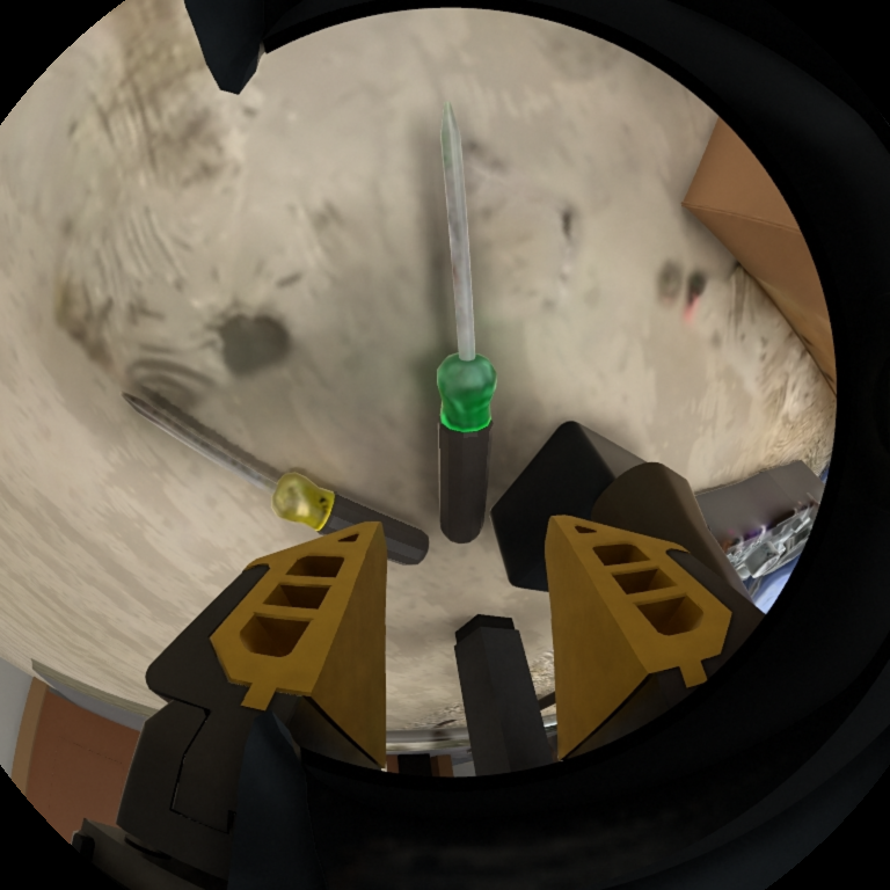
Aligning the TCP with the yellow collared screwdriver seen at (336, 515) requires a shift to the left.
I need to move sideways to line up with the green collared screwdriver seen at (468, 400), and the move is 0.3 centimetres to the right.
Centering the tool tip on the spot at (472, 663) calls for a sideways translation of 1.6 centimetres to the right.
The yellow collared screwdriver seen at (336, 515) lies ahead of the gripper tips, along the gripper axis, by 5.7 centimetres.
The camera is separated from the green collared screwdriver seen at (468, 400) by 14.2 centimetres.
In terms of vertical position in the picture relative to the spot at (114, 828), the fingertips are further up.
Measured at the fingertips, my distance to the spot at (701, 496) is 23.0 centimetres.
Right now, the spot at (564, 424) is 10.1 centimetres from the gripper tips.
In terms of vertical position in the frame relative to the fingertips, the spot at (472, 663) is further down.
